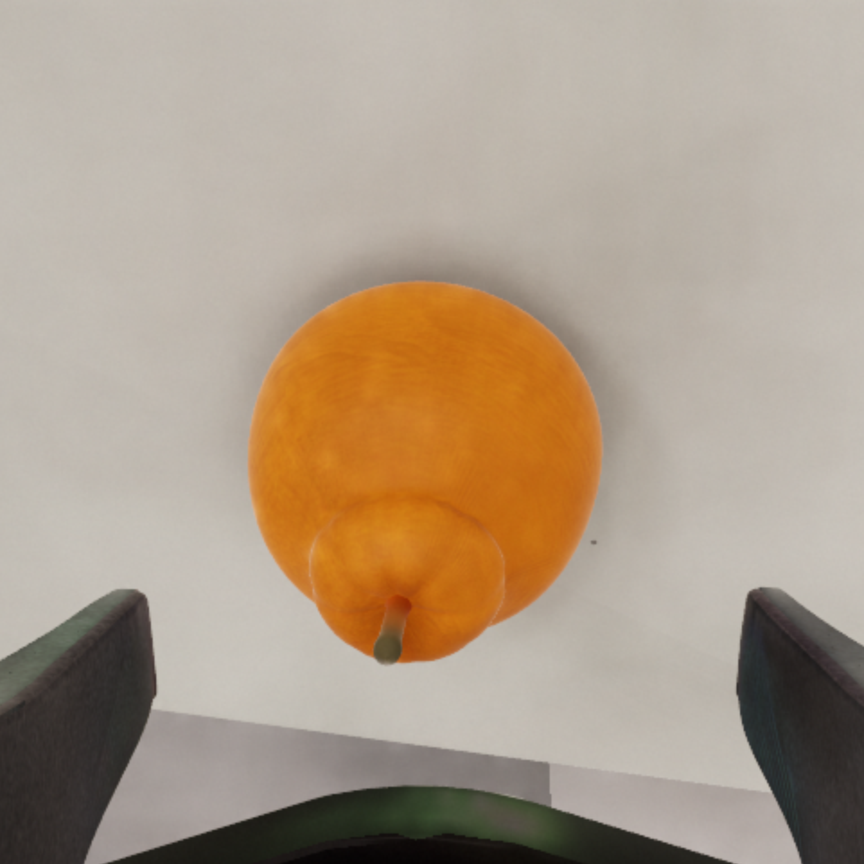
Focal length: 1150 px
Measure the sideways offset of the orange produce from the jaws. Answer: 0.007 m left.
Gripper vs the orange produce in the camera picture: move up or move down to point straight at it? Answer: Up.
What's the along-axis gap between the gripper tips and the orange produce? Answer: About 0.045 m.
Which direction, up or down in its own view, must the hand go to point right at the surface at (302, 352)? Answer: Up.
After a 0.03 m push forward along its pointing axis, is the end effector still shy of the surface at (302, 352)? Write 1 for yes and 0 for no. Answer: 1
